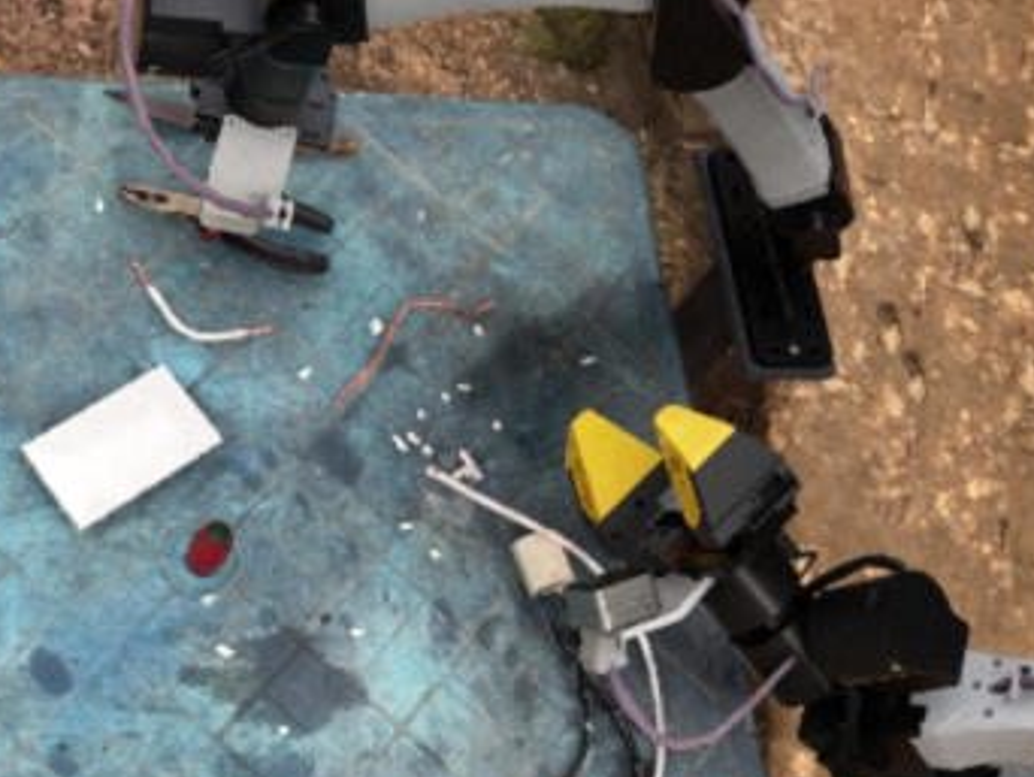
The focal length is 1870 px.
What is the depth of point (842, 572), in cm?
106.4
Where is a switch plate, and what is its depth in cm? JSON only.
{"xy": [77, 455], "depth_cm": 129.1}
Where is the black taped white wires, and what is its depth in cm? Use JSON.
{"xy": [582, 681], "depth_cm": 133.4}
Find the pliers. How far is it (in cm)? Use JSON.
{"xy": [252, 243], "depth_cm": 140.1}
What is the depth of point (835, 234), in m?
1.413
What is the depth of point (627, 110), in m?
2.529
